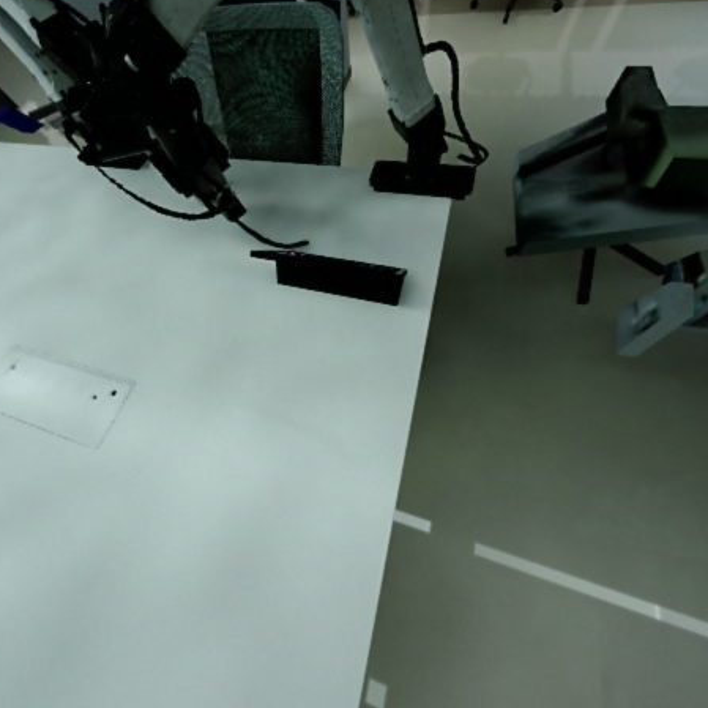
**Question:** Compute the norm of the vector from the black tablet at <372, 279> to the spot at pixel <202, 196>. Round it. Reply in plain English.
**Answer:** Between the black tablet at <372, 279> and the spot at pixel <202, 196>, the distance is 29 cm.

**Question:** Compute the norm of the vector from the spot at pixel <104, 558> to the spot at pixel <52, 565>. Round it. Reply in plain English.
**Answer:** Between the spot at pixel <104, 558> and the spot at pixel <52, 565>, the distance is 7 cm.

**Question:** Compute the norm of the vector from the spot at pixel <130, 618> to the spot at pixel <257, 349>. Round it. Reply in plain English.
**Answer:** Between the spot at pixel <130, 618> and the spot at pixel <257, 349>, the distance is 37 cm.

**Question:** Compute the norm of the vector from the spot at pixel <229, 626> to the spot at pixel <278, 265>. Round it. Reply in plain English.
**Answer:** Between the spot at pixel <229, 626> and the spot at pixel <278, 265>, the distance is 50 cm.

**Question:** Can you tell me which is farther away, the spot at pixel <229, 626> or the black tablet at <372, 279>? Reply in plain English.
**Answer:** Seen from the camera, of the spot at pixel <229, 626> and the black tablet at <372, 279> the further one is the black tablet at <372, 279>.

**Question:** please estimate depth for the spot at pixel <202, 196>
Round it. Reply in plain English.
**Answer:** Along the camera's viewing axis, the spot at pixel <202, 196> is 42 cm out.

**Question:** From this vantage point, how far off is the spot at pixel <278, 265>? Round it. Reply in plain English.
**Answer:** Seen from the camera, the spot at pixel <278, 265> lies at a depth of 53 cm.

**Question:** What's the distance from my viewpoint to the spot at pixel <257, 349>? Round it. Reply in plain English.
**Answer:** The distance from the camera to the spot at pixel <257, 349> is 51 cm.

